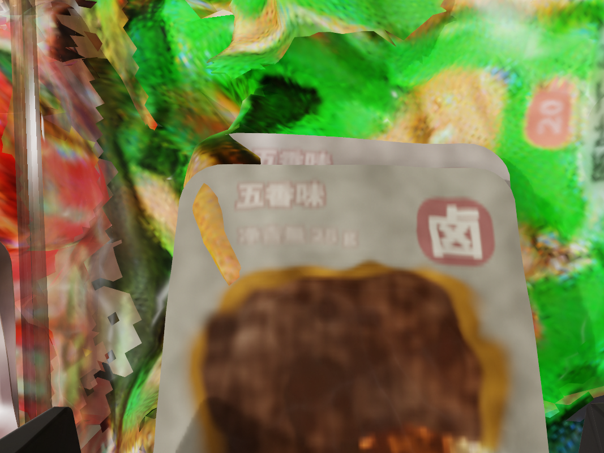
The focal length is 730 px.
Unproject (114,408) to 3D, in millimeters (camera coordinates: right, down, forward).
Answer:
(-53, 51, 207)

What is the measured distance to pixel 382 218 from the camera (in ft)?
0.531

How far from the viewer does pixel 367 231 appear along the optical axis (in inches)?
6.32

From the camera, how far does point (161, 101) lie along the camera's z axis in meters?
0.212

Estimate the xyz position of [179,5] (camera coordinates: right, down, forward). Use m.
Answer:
(-0.035, -0.063, 0.209)

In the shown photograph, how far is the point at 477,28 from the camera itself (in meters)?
0.205

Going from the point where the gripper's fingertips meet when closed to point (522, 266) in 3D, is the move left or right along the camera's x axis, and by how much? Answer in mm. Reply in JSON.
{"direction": "right", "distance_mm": 43}

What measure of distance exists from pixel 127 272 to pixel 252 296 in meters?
0.075

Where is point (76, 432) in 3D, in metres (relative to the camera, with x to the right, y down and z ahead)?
(-0.036, 0.033, 0.117)

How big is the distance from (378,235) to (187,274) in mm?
43

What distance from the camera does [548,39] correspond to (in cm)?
19.7

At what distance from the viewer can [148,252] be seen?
8.49 inches

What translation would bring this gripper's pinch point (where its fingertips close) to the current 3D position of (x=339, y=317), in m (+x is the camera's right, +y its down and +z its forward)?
(0.003, -0.015, 0.031)

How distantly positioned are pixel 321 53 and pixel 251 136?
4.2 cm

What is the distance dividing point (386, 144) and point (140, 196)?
73 mm

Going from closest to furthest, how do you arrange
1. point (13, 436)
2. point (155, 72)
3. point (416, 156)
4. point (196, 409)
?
point (13, 436) < point (196, 409) < point (416, 156) < point (155, 72)

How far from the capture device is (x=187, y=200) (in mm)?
166

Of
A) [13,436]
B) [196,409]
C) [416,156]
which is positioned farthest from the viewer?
[416,156]

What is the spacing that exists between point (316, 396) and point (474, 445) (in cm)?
3.1

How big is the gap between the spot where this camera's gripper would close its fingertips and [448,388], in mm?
34

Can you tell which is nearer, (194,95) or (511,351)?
(511,351)

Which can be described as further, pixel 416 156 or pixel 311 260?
pixel 416 156

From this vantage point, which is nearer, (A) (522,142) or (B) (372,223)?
(B) (372,223)

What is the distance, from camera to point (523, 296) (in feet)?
0.502

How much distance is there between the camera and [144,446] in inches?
6.77

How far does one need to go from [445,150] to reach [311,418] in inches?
3.02
